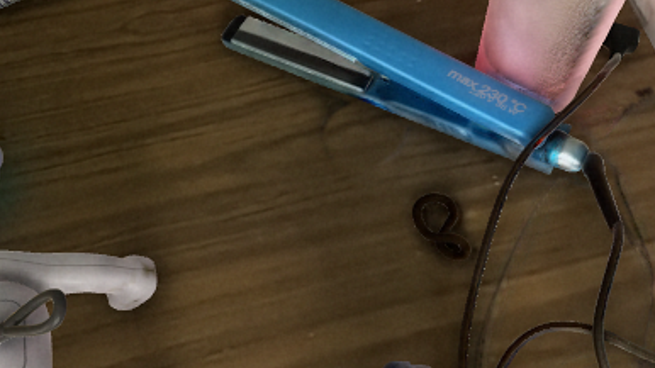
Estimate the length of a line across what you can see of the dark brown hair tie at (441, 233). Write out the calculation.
True size ≈ 4.6 cm
Endpoints: (428, 193), (450, 259)
Size in the image = √((450 - 428)² + (259 - 193)²) = 70 px
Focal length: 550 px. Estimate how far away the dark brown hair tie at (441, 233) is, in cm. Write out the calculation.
Distance from the camera = focal length · true size / size in the image = 550 · 4.6 / 70 = 36.1 cm
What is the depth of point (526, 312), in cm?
32.9
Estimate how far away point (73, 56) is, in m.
0.411
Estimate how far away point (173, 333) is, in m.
0.330
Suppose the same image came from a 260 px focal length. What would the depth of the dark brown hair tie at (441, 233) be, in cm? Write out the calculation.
Distance from the camera = focal length · true size / size in the image = 260 · 4.6 / 70 = 17.1 cm
